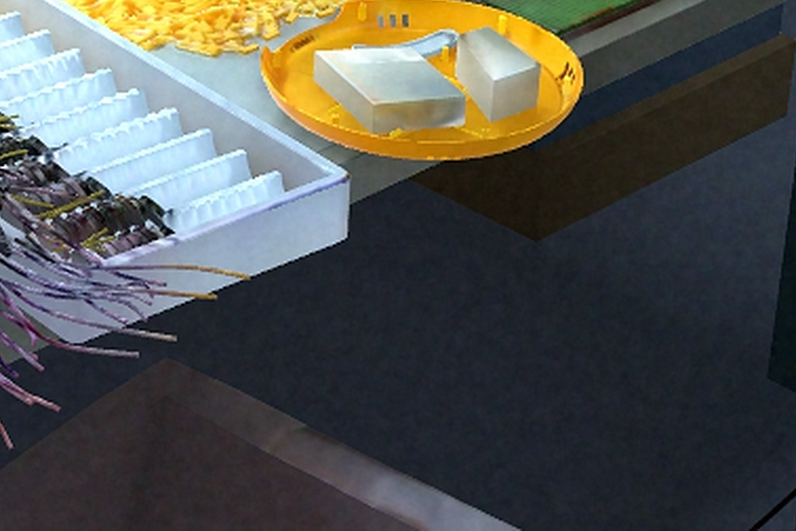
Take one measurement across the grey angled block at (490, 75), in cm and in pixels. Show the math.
Real span ≈ 4.2 cm
Endpoints: (467, 93), (524, 51)
Span in the image = sqrt((524 - 467)^2 + (93 - 51)^2) = 71 px
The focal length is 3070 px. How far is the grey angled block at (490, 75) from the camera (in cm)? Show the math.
Distance from the camera = focal length * real span / span in the image = 3070 * 4.2 / 71 = 181.6 cm
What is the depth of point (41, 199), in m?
1.641
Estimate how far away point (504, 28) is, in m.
1.896
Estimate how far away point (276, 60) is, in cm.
183.9
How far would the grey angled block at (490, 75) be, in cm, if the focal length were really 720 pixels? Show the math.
Distance from the camera = focal length * real span / span in the image = 720 * 4.2 / 71 = 42.6 cm
